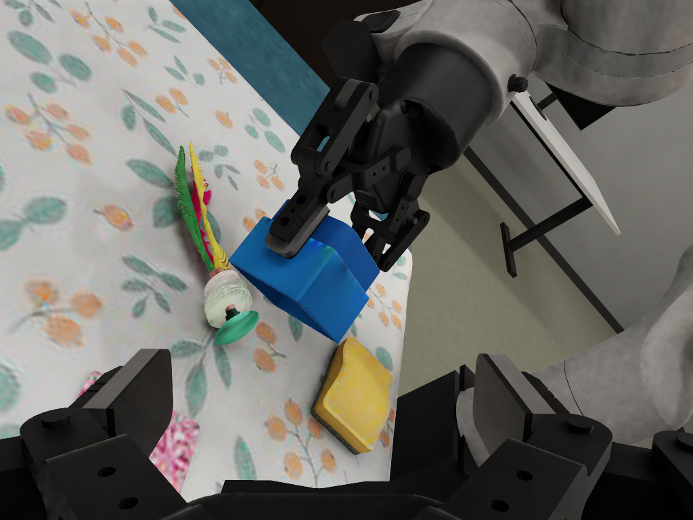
what's the gap in depth from the blue box at (320, 272) to the feather toy at (218, 303)
13.0 cm

what's the gap in depth from the spot at (54, 260) to the yellow sponge at (359, 388)
12.3 cm

what's the gap in depth from the spot at (336, 462) to the spot at (594, 411)
9.8 cm

what's the gap in depth from the spot at (344, 227) to the spot at (564, 28)
4.4 cm

Give me the depth of the spot at (351, 375).
47.9 cm

Now find how far the feather toy at (218, 303) is from the yellow sponge at (359, 388).
15.6 cm

